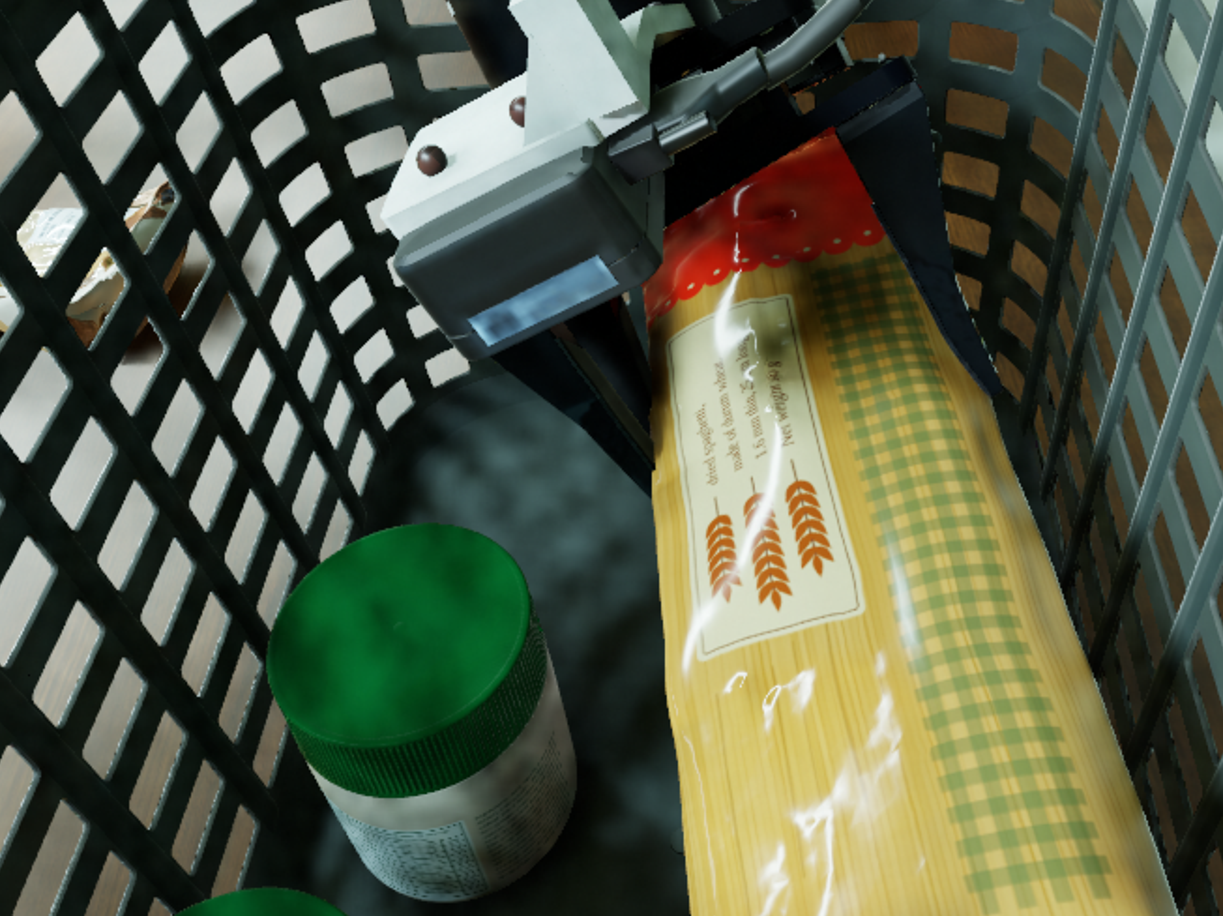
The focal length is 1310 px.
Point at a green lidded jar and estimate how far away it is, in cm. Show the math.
Location: (465, 827)
Opposite edges: (355, 848), (573, 747)
Span in the image = √((573 - 355)² + (848 - 747)²) = 240 px
Actual span ≈ 6.2 cm
Depth = focal length × actual span / span in the image = 1310 × 6.2 / 240 = 33.8 cm
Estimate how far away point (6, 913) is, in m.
0.26
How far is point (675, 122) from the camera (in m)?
0.23
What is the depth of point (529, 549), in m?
0.45
